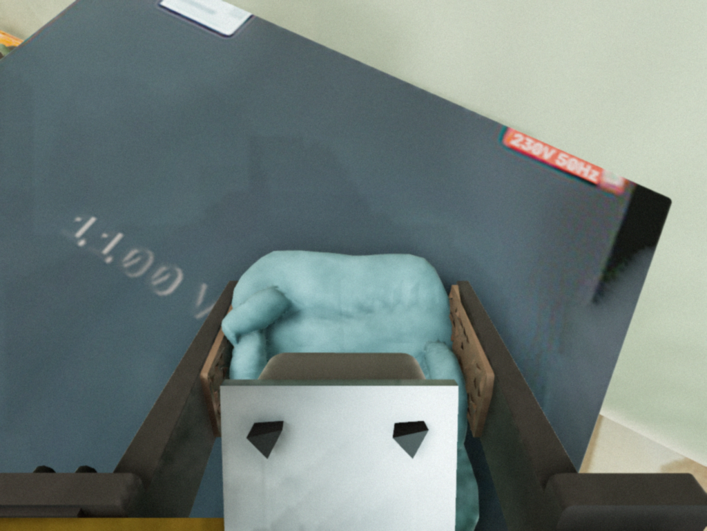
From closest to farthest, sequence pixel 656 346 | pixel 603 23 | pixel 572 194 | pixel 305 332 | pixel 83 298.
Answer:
1. pixel 305 332
2. pixel 83 298
3. pixel 572 194
4. pixel 603 23
5. pixel 656 346

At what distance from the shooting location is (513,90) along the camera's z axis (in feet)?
0.904

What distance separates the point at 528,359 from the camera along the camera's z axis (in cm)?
16.6

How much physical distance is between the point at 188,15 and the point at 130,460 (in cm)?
24.3

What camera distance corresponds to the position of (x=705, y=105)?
226 mm

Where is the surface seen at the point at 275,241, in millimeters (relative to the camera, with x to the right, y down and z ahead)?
(-35, -11, 184)

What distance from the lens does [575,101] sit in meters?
0.260

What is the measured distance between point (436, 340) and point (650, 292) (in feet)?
1.133

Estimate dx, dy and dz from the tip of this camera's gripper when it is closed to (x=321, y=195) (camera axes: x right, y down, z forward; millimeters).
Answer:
(-13, -50, 41)

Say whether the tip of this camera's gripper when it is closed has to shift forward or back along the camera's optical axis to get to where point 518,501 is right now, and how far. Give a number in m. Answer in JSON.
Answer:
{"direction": "back", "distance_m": 0.061}

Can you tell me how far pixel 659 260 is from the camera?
0.342 metres

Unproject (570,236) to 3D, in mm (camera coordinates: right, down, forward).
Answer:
(97, -13, 187)

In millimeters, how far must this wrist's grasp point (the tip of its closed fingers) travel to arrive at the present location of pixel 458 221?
72

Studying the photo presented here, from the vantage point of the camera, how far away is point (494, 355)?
113mm

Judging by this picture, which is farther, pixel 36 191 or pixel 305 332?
pixel 36 191

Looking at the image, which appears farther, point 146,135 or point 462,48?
point 462,48

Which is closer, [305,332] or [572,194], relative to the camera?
[305,332]

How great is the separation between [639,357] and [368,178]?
476mm

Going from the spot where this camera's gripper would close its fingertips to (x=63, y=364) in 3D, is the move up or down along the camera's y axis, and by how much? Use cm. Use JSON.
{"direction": "down", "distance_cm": 2.2}

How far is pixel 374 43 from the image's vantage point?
29.6 cm

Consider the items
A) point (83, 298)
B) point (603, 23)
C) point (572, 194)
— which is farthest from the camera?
point (603, 23)

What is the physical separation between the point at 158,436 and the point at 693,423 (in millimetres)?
746

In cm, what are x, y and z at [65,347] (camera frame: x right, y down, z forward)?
(-11.5, 3.3, 16.6)

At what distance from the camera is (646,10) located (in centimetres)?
20.3

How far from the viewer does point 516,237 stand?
7.33 inches

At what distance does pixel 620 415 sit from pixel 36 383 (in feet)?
2.674

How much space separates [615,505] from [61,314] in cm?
19.4
